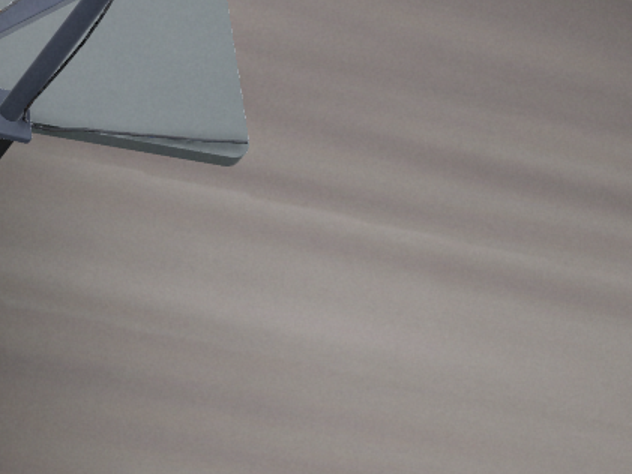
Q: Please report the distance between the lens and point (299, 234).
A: Maybe 6.00 metres.
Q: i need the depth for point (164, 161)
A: Its depth is about 5.96 metres.
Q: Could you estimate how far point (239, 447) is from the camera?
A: Its depth is about 5.75 metres.
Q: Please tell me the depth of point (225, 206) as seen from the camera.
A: The camera is 5.96 metres from point (225, 206).
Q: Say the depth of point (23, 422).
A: Roughly 5.60 metres.
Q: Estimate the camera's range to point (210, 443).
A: Maybe 5.73 metres.
